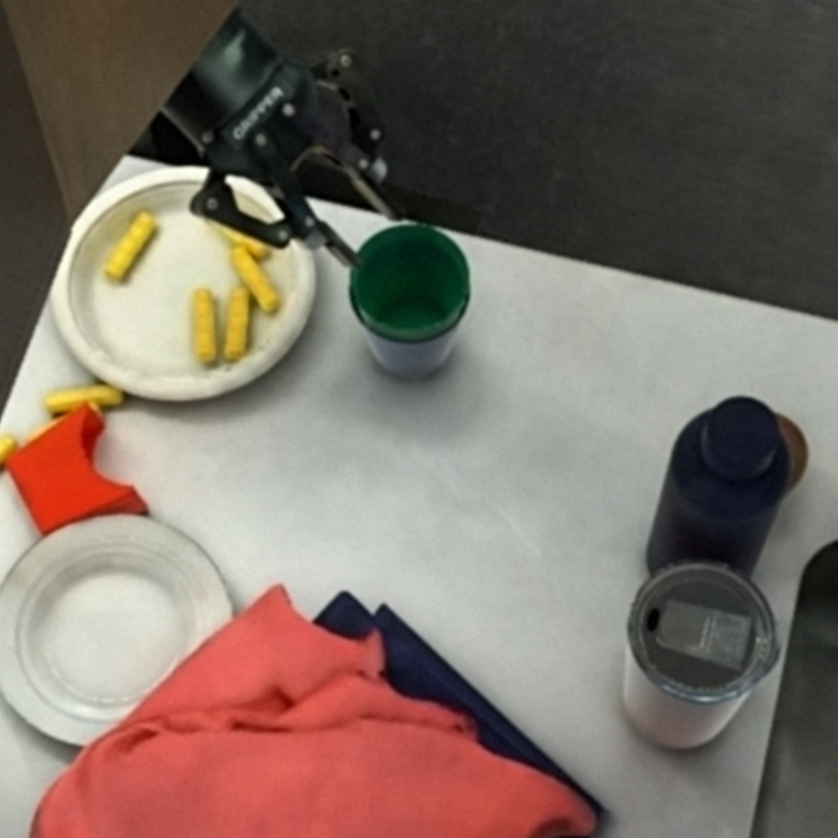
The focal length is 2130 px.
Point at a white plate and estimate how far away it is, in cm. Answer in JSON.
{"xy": [189, 255], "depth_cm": 149.5}
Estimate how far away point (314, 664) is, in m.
1.35
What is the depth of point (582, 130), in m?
2.57
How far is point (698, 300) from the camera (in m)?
1.50
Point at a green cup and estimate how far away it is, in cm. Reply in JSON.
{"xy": [424, 277], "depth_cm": 144.9}
